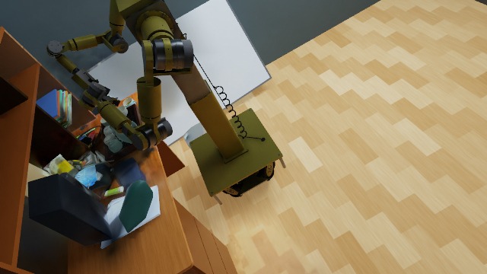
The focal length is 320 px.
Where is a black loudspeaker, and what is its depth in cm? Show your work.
Position in the image: (62, 197)
Endpoints: (28, 188), (111, 230)
Apparent span = sqrt((111 - 28)**2 + (230 - 188)**2) = 93 px
True span ~ 36.1 cm
Depth = focal length * true span / apparent span = 320 * 36.1 / 93 = 124.2 cm
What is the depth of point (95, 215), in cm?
135.2
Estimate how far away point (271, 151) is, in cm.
198.1
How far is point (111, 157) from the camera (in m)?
1.628
